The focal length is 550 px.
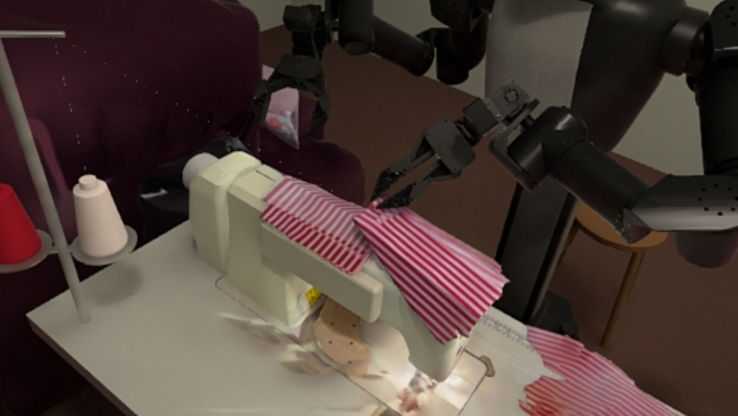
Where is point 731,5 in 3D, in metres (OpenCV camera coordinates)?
(0.520, -0.290, 0.747)

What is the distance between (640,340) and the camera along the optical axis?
2009 mm

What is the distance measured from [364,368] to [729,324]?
5.999 ft

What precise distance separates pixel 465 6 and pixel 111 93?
87.5 centimetres

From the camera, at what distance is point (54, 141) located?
51.01 inches

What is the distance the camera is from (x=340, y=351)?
992mm

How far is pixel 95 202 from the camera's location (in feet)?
2.745

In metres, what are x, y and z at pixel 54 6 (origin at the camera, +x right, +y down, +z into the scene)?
(-0.741, -0.477, 1.350)

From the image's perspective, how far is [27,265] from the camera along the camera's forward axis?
86.6 centimetres

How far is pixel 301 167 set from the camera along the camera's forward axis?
1990mm

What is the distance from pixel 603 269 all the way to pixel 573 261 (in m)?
0.128

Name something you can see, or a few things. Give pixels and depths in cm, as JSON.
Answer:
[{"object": "white thread cone", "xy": [97, 213], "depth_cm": 84.7}, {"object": "cream sewing machine", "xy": [406, 359], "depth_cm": 99.2}, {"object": "red thread cone", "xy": [6, 246], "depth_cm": 84.6}]

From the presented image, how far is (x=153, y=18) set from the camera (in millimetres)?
1440

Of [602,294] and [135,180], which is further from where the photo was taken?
[602,294]

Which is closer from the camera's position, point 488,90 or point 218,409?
point 218,409

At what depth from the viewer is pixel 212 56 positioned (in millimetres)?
1560

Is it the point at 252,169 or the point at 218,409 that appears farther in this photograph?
the point at 252,169

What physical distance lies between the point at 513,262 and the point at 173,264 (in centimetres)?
83.0
